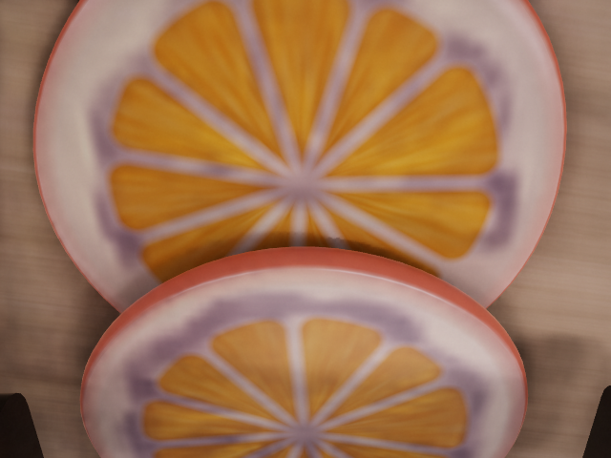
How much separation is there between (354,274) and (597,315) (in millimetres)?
37

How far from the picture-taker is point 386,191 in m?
0.065

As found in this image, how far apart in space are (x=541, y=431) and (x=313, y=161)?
55 millimetres

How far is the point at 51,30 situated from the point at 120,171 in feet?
0.050

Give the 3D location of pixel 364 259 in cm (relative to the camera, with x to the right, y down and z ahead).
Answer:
(0.6, 0.3, 6.3)

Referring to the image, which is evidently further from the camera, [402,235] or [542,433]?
[542,433]

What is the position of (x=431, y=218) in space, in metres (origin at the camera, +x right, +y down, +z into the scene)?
(0.014, -0.001, 0.066)

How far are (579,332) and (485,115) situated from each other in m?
0.036

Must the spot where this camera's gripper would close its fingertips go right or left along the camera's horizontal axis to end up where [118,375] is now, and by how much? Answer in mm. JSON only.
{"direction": "left", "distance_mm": 24}

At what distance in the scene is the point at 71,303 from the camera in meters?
0.076

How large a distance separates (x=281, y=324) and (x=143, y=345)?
0.016 m

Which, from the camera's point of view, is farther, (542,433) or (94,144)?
(542,433)

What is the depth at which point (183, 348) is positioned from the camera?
68 millimetres

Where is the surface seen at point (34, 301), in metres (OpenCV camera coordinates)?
(-0.034, 0.009, 0.076)

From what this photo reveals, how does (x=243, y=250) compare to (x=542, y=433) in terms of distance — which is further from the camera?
(x=542, y=433)

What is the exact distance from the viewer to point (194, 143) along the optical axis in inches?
2.44

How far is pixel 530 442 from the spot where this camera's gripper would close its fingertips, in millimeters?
32

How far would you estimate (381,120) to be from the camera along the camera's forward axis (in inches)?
2.40

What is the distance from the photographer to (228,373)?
7.0cm

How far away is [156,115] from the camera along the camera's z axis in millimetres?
60

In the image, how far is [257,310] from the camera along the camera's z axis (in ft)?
0.212

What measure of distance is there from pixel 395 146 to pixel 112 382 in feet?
0.140

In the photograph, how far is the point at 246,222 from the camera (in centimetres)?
6.6

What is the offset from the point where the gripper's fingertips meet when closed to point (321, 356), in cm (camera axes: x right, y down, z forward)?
(-0.1, -1.0, -1.4)
